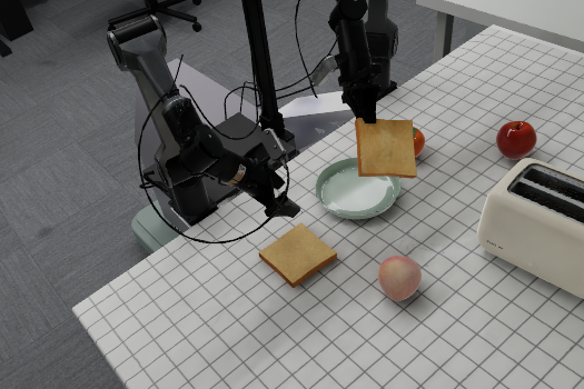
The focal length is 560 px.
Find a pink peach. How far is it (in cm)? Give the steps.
Pixel: (394, 269)
Opposite edges: (383, 261), (414, 292)
Size in pixels = sqrt((414 - 383)^2 + (292 - 261)^2) = 44 px
Real size: about 7.6 cm
Depth = focal length * real size / size in pixels = 560 * 7.6 / 44 = 96.7 cm
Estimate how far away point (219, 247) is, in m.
1.202
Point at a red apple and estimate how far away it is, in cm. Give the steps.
Pixel: (511, 145)
Opposite edges: (502, 126), (529, 152)
Size in pixels = sqrt((529 - 502)^2 + (152 - 126)^2) = 37 px
Real size: about 7.8 cm
Depth = focal length * real size / size in pixels = 560 * 7.8 / 37 = 118.1 cm
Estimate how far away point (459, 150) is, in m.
1.275
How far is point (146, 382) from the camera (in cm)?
101.0
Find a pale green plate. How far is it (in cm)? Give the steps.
Pixel: (336, 193)
Opposite edges: (319, 174), (390, 206)
Size in pixels = sqrt((390 - 319)^2 + (206 - 174)^2) = 78 px
Real size: about 17.6 cm
Depth = focal length * real size / size in pixels = 560 * 17.6 / 78 = 126.4 cm
